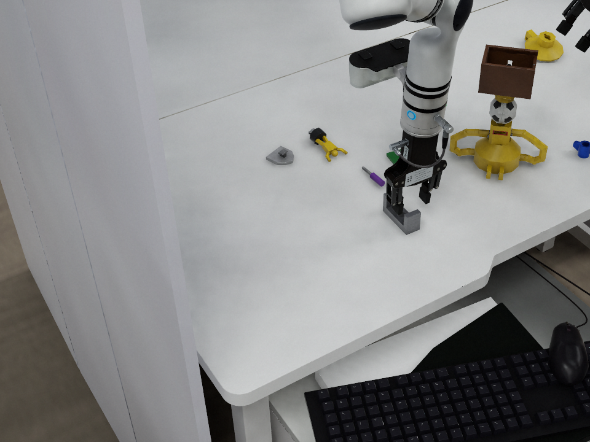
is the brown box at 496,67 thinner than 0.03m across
No.
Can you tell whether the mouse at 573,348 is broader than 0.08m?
No.
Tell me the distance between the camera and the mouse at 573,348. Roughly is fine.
1.2m.
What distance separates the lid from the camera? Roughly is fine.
1.7m.
